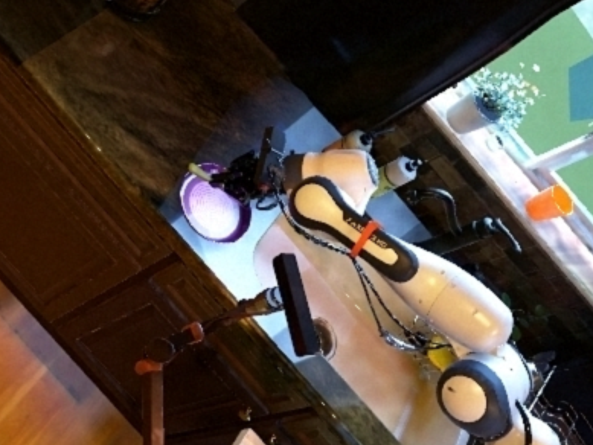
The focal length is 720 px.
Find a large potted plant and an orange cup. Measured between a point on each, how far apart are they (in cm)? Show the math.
Large potted plant: at (462, 116), depth ≈ 169.3 cm
Orange cup: at (557, 200), depth ≈ 175.2 cm
Difference across the image ≈ 32.2 cm
Depth difference = 175.2 − 169.3 = 5.9 cm
Total distance = √(difference across the image² + depth difference²) = √(32.2² + 5.9²) = 32.7 cm
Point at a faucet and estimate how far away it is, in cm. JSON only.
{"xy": [482, 227], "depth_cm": 172.3}
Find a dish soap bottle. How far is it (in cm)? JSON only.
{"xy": [389, 171], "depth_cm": 174.2}
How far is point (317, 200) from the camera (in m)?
1.281
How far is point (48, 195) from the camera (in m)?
1.712
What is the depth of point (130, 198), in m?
1.513
